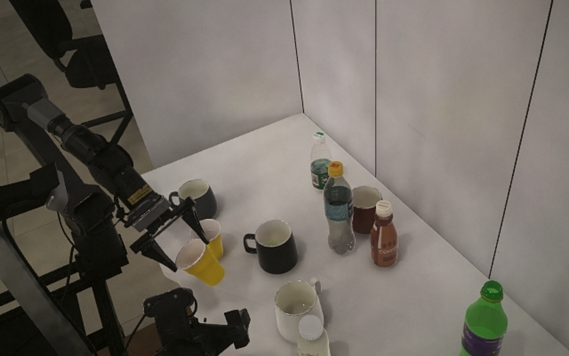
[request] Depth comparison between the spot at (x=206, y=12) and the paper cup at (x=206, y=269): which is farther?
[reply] spot at (x=206, y=12)
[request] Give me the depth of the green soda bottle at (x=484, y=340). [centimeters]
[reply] 76.5
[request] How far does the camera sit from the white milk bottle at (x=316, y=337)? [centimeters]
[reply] 82.6
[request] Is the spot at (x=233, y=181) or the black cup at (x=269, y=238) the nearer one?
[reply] black cup at (x=269, y=238)
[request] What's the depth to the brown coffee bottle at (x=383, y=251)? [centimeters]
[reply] 104.6
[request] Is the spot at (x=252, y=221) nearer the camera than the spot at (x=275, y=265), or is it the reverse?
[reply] spot at (x=275, y=265)
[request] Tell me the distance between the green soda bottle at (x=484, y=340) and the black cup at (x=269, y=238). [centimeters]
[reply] 53.0
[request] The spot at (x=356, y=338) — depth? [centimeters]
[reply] 96.3
